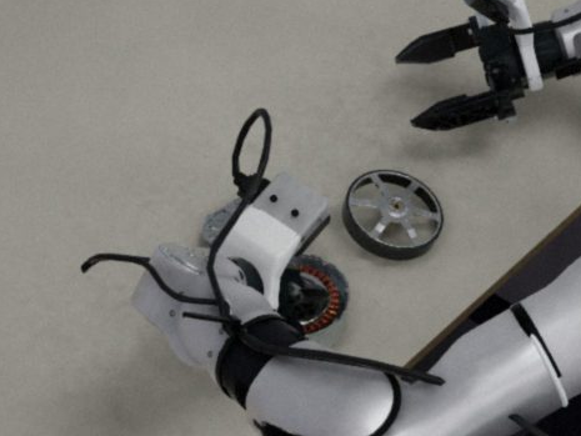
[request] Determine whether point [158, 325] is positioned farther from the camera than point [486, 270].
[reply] No.
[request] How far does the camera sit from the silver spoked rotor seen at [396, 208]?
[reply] Around 1.48m.
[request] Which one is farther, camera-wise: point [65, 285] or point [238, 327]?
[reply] Point [65, 285].
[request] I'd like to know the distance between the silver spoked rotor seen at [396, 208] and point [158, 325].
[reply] Around 0.36m.
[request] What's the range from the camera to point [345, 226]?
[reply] Around 1.47m.
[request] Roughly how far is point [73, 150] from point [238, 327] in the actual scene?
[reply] Around 0.50m.
